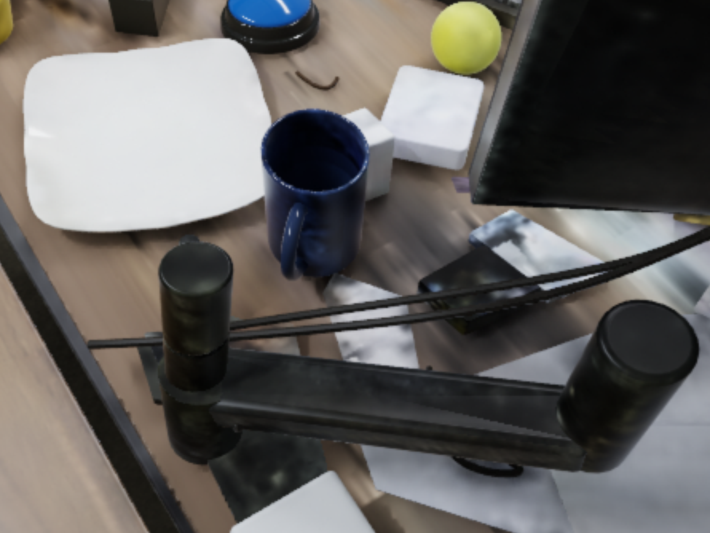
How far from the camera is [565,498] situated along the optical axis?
21.59 inches

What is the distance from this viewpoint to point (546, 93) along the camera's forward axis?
0.46 m

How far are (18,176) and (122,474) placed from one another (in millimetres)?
825

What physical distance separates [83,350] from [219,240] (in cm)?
13.6

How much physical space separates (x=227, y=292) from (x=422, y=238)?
29.2 cm

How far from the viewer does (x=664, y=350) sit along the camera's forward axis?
1.311ft

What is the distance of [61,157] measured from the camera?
703mm

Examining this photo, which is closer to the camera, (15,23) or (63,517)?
(63,517)

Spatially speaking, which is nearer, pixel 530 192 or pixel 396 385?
pixel 396 385

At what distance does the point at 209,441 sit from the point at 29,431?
10.9cm

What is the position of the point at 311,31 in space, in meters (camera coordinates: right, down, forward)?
(-0.041, -0.223, 0.809)

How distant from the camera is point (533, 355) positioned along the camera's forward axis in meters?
0.62

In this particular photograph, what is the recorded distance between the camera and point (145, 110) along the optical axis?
29.35 inches

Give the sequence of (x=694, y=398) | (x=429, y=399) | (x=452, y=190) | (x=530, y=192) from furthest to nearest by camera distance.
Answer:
(x=452, y=190) > (x=694, y=398) > (x=530, y=192) > (x=429, y=399)

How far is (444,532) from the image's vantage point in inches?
21.14

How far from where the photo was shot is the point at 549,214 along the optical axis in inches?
27.67

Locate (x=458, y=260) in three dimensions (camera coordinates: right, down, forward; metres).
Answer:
(0.080, -0.004, 0.643)
